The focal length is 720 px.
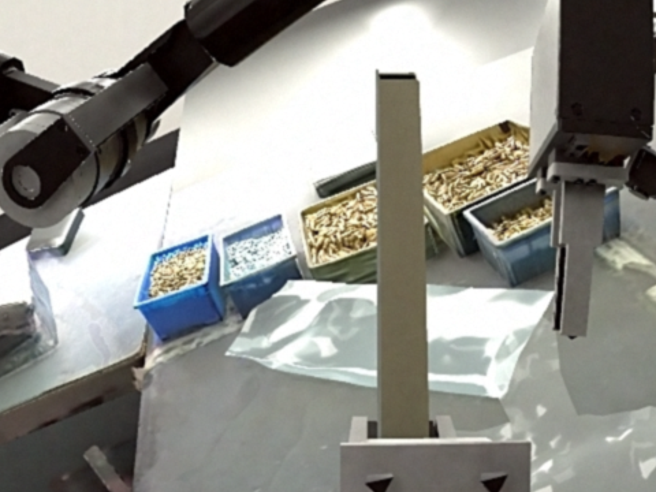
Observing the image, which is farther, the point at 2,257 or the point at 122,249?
the point at 122,249

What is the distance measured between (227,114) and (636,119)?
1.596 metres

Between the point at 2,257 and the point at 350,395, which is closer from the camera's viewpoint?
the point at 350,395

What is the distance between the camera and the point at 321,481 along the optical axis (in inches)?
21.52

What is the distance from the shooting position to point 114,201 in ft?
4.912

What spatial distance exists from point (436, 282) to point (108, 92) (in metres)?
0.438

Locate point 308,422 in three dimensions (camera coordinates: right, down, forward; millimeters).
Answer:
(-18, 155, 618)

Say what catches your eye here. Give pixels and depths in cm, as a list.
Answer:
- plastic bag (308, 315): 71.3 cm
- bright blue bin (166, 310): 83.2 cm

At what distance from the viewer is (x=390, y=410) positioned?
0.610ft

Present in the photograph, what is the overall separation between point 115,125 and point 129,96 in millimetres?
34

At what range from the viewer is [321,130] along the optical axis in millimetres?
1368

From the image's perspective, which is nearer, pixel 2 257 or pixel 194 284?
pixel 194 284

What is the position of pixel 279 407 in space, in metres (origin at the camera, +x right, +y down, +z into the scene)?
(-0.045, 0.149, 0.653)

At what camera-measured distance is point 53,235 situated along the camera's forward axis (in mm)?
1363

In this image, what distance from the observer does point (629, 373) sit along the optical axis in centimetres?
51.7

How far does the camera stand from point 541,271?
67.7 centimetres

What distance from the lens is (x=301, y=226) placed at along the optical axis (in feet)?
2.908

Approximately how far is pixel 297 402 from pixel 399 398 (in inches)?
18.80
